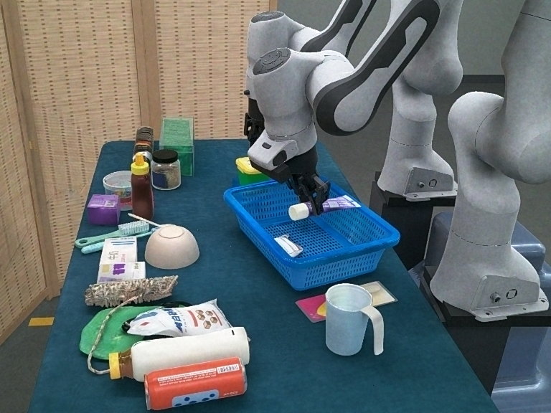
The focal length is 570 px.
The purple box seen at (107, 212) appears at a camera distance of 1.35 m.
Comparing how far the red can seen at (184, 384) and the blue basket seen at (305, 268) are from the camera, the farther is the blue basket.
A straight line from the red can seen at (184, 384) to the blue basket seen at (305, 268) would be 0.33 m long.
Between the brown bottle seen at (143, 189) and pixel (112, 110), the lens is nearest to the brown bottle seen at (143, 189).
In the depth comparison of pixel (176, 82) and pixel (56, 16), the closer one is pixel (56, 16).
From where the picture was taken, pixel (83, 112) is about 2.06 m away.
